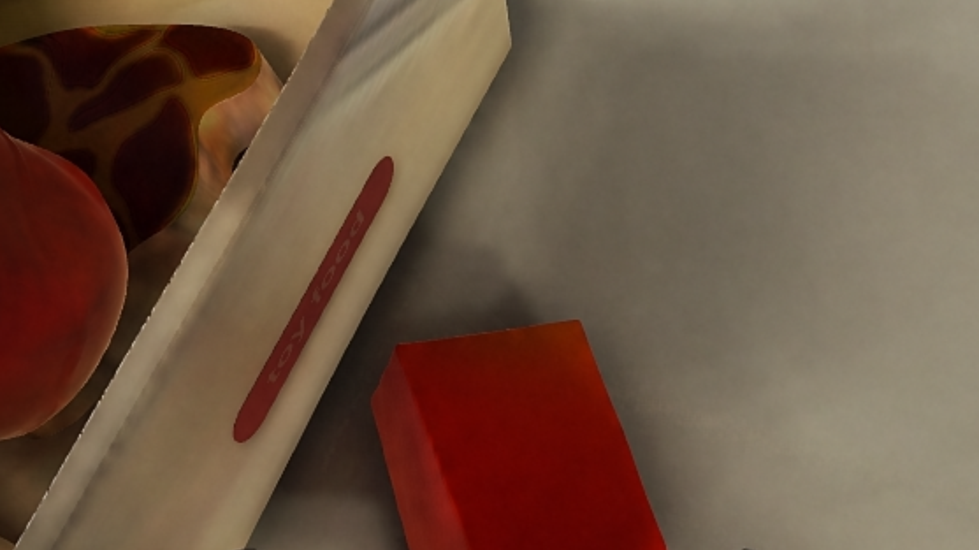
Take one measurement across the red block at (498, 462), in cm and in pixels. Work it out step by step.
Physical span ≈ 4.0 cm
Edge pixels: (393, 493), (621, 428)
Span in the image = √((621 - 393)² + (493 - 428)²) = 237 px
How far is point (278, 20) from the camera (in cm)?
18.4
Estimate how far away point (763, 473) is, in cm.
16.9
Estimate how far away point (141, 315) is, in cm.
17.2
